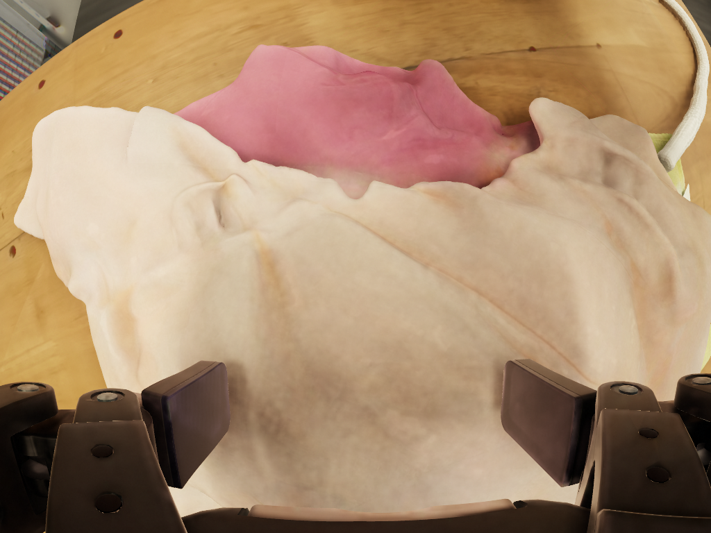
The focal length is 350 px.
Question: distance camera the white rope at x=680, y=139
(Unit: mm)
Answer: 137

Question: Compare the depth of pixel x=498, y=50 and pixel x=578, y=139; which is closer to the camera?
Answer: pixel x=578, y=139

Question: What is the true 3D distance from pixel x=100, y=337 to the white rope at x=680, y=139? (Unit: mm)
Answer: 336

Question: In this picture, how far from the camera is pixel x=606, y=187? (Unit: mm)
Answer: 128

Question: Can you measure pixel x=578, y=139 to pixel x=12, y=295? (Unit: mm)
Answer: 356

Question: Quick sanity check: pixel x=454, y=75 more than 300 mm out from the camera?
Answer: No

Question: What's the depth to pixel x=100, y=337? (Unit: mm)
Answer: 138

Question: What's the camera depth reading for pixel x=264, y=454? (Unit: mm)
Answer: 96

